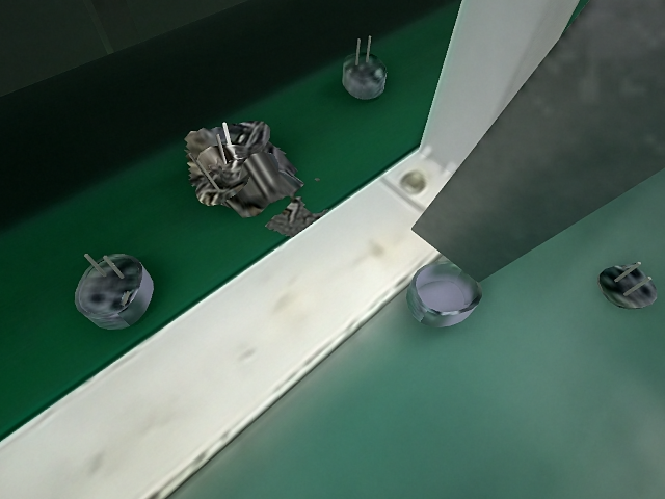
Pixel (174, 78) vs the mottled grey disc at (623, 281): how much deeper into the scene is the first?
6.8cm
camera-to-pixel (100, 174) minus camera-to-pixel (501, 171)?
12.7cm
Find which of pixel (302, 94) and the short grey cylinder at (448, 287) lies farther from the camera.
Pixel (302, 94)
